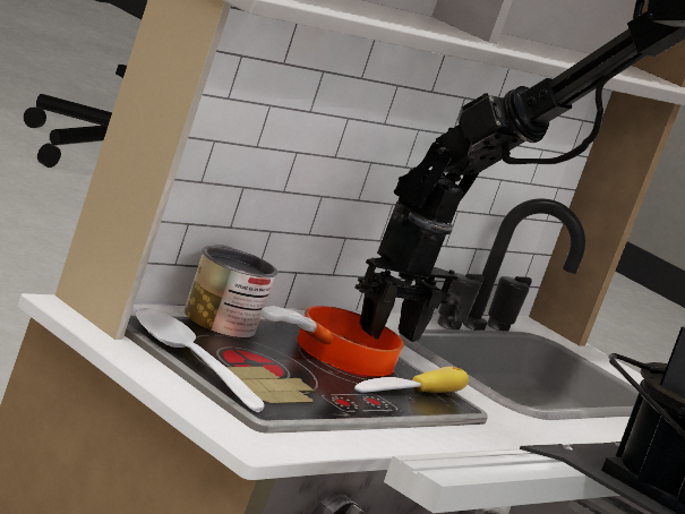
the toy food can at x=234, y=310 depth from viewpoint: 1.4 metres
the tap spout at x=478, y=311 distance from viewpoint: 1.7 metres
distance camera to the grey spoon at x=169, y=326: 1.4 metres
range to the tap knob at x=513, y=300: 1.7 metres
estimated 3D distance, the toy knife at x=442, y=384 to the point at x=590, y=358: 0.4 metres
